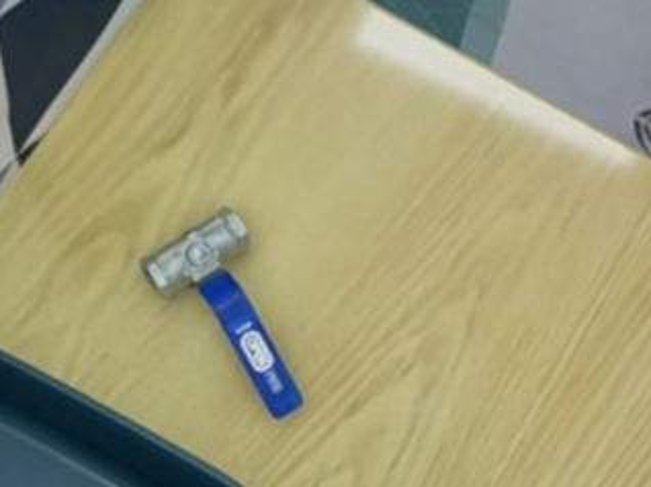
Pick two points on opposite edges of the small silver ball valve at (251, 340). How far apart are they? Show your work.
Physical size: about 10.3 cm
Edge pixels: (182, 232), (295, 408)
Size in pixels = sqrt((295 - 182)^2 + (408 - 232)^2) = 209 px
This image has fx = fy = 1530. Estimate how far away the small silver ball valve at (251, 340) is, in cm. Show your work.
Depth = focal length * physical size / size in pixels = 1530 * 10.3 / 209 = 75.4 cm
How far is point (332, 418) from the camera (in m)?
0.754
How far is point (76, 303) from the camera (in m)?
0.773
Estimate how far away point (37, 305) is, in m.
0.774
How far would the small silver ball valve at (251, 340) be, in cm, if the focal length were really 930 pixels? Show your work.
Depth = focal length * physical size / size in pixels = 930 * 10.3 / 209 = 45.8 cm
